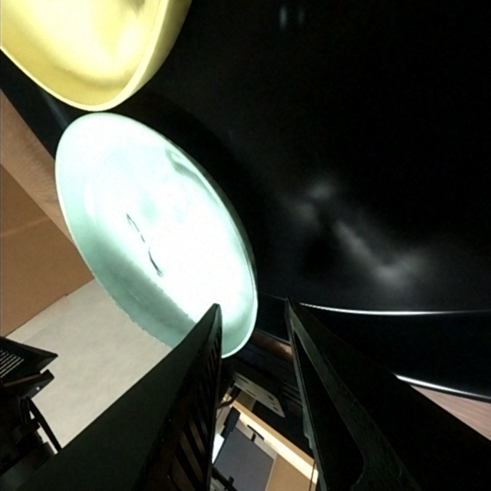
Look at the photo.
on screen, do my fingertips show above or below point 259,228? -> In the shot, the fingertips are below point 259,228.
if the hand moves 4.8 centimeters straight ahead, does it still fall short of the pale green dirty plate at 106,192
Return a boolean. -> true
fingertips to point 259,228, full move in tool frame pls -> Measured from the fingertips in the gripper frame, point 259,228 lies 0.4 centimeters right, 3.9 centimeters up and 2.4 centimeters forward.
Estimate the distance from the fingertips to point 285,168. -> Estimated at 7.2 centimeters.
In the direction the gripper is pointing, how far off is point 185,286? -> 4.9 centimeters.
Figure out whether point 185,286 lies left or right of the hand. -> From what I can see, left.
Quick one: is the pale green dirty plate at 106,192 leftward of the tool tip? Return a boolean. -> true
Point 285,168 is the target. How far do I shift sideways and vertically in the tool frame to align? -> To center point 285,168 on the tool axis, the gripper moves 1.3 centimeters right and 7.1 centimeters up.
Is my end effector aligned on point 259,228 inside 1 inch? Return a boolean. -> false
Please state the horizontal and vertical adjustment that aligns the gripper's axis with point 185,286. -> Aligning the claw with point 185,286 in the gripper's frame takes 5.5 centimeters left and 2.3 centimeters down.
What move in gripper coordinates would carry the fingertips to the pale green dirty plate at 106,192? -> It's 11.7 centimeters left, 5.1 centimeters up and 7.9 centimeters forward in the gripper's frame.
